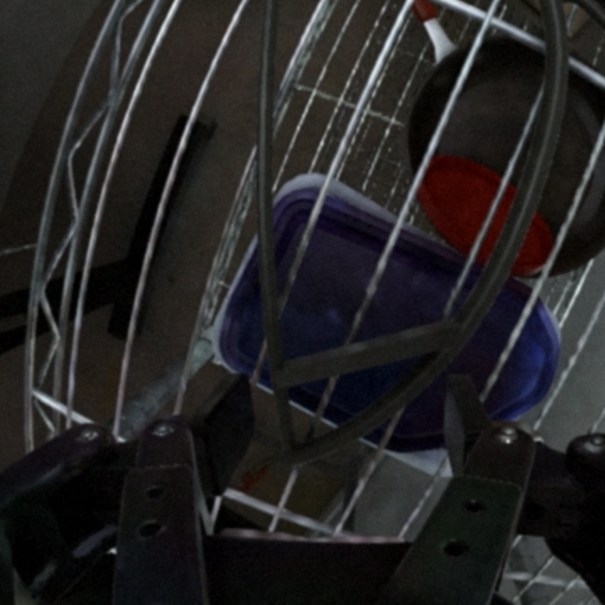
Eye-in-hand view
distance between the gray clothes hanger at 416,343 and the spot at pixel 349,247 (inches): 7.7
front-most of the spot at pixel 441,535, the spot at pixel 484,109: spot at pixel 441,535
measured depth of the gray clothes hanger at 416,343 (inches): 5.7
